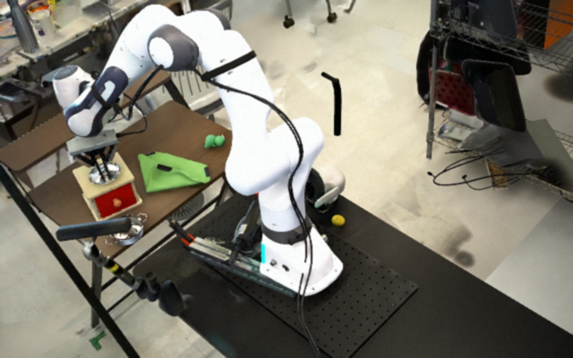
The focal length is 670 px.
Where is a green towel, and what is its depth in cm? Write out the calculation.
Pixel: (169, 174)
Opposite edges: (142, 173), (202, 163)
Apparent span = sqrt((202 - 142)**2 + (173 - 163)**2) = 61 px
True span ~ 19.5 cm
Depth = focal length * true span / apparent span = 670 * 19.5 / 61 = 214.2 cm
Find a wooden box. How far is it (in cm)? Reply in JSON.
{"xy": [124, 199], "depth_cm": 202.9}
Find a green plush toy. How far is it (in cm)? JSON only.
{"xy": [209, 140], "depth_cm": 222.7}
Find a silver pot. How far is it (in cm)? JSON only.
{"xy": [132, 237], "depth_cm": 192.7}
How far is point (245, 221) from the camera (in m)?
1.863
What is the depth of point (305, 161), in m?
1.543
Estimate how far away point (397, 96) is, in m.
3.522
